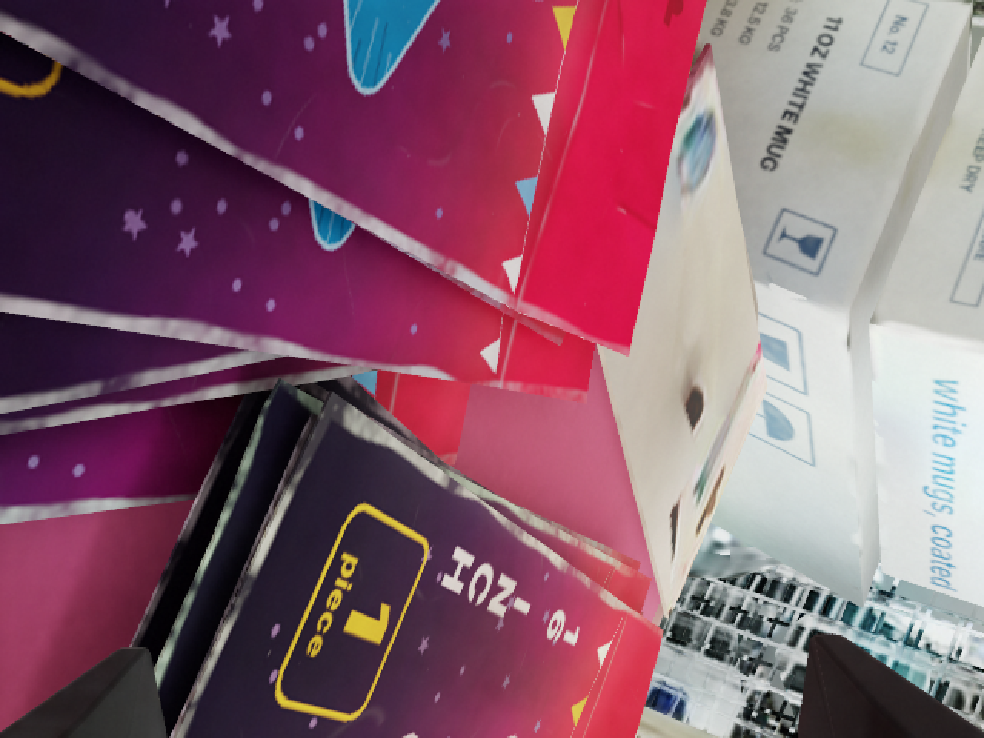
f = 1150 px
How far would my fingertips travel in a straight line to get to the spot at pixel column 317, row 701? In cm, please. approx. 11.3 cm
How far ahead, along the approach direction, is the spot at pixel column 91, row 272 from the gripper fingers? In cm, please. approx. 5.9 cm
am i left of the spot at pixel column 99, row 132 no
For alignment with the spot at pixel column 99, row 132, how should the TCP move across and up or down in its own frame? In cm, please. 5.1 cm left, then 4.0 cm up
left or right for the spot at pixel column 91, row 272 left
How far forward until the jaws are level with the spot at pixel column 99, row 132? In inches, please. approx. 2.5 in
